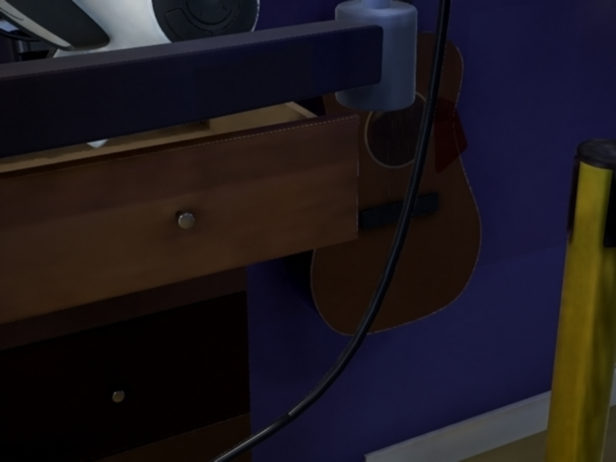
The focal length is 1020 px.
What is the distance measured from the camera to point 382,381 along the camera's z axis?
2.02m

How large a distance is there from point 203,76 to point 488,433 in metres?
1.97

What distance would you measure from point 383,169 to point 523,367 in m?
0.78

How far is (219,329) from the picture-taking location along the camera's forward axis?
4.087 feet

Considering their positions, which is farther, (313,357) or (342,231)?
(313,357)

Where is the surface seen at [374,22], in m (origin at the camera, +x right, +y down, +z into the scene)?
(0.026, -0.083, 0.410)

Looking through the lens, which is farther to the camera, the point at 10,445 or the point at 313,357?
the point at 313,357

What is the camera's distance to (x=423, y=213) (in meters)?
1.67

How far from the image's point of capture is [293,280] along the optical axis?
1684 mm

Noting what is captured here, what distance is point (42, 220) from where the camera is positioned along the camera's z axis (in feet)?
2.65

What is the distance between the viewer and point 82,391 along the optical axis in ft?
3.89

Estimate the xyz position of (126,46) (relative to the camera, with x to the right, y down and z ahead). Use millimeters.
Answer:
(-109, -110, 613)

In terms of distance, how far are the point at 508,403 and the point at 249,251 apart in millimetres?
1446

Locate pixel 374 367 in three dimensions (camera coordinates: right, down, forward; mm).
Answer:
(129, 266, 1991)

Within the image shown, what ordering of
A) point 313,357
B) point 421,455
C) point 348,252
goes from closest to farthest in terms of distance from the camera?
point 348,252
point 313,357
point 421,455

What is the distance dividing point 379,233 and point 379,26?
1.25 m

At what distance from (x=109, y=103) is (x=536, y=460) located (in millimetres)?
2032

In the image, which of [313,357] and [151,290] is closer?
[151,290]

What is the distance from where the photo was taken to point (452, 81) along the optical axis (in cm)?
163.2

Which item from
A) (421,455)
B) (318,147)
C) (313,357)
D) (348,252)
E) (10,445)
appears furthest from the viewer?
(421,455)

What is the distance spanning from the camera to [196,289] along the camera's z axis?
120.8 centimetres

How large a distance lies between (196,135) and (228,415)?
37.0 centimetres

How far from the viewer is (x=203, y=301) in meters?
1.23
